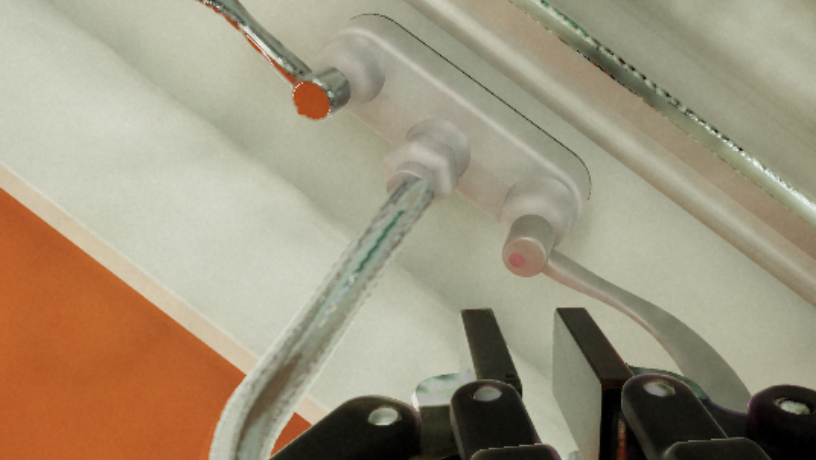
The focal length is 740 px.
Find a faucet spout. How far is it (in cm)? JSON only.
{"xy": [244, 440], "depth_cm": 17.6}
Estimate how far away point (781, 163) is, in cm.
32.2
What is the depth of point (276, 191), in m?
0.388
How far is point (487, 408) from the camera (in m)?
0.116
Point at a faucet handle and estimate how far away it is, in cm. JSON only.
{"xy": [320, 89], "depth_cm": 28.4}
